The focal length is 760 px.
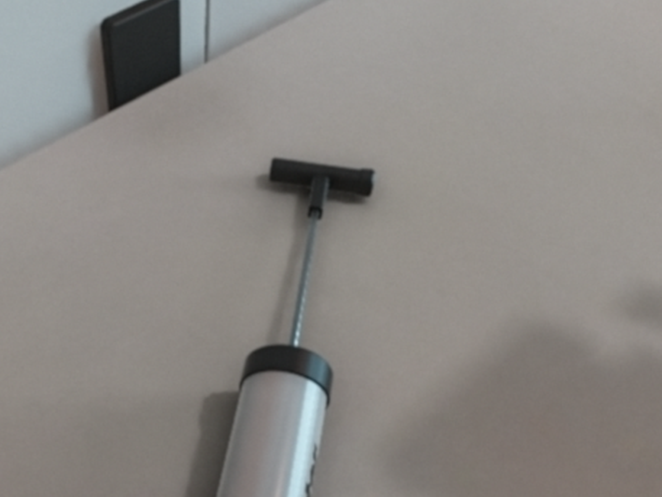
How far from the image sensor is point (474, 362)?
35.9 cm

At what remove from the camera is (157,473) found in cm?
29.5

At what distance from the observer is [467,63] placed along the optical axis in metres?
0.52

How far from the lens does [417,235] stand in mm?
409

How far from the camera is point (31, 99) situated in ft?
1.37

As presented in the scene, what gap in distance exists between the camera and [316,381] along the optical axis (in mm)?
298

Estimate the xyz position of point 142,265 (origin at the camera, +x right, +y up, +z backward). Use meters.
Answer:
(-0.095, -0.009, -0.368)

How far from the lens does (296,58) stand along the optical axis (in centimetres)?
49.9

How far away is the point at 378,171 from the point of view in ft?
1.44

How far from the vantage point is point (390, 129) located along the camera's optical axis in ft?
1.52

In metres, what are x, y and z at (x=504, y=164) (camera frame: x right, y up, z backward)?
(0.092, 0.044, -0.455)
